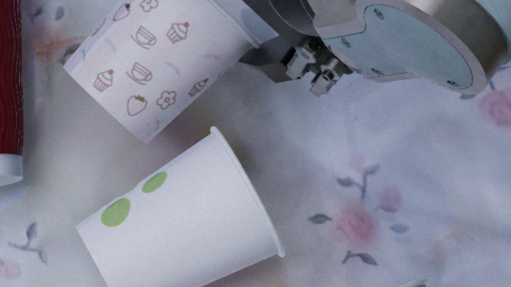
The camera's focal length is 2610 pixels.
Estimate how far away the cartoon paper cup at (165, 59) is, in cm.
121.9
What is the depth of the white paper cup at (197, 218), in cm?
122.3
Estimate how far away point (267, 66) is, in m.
1.215
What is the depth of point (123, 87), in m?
1.208
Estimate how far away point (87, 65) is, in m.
1.214
